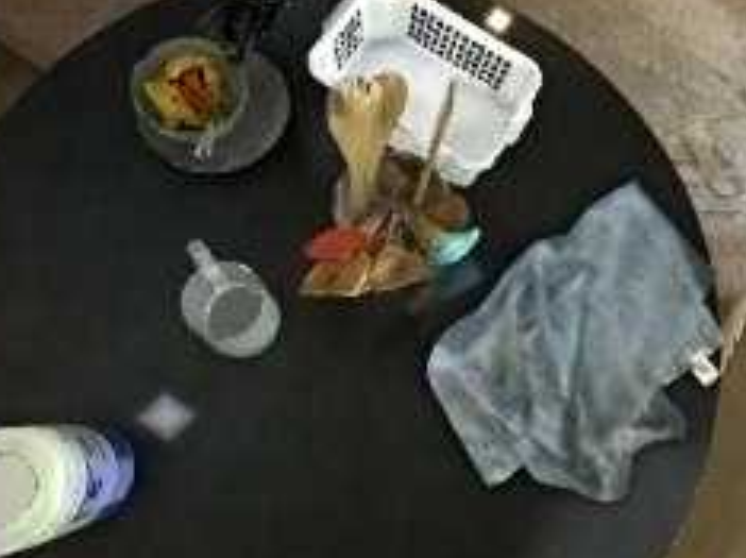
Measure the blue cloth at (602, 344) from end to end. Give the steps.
True span ≈ 45.2 cm
Edges: (475, 466), (697, 254)
Apparent span = √((697 - 475)² + (466 - 254)²) = 307 px
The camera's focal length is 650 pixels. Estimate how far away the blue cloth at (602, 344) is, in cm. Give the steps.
Distance from the camera = focal length × true span / apparent span = 650 × 45.2 / 307 = 95.7 cm
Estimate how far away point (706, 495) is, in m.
1.380
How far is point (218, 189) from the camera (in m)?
0.884
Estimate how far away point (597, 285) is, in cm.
93.2
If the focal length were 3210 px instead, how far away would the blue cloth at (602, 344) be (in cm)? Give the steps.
Distance from the camera = focal length × true span / apparent span = 3210 × 45.2 / 307 = 472.6 cm
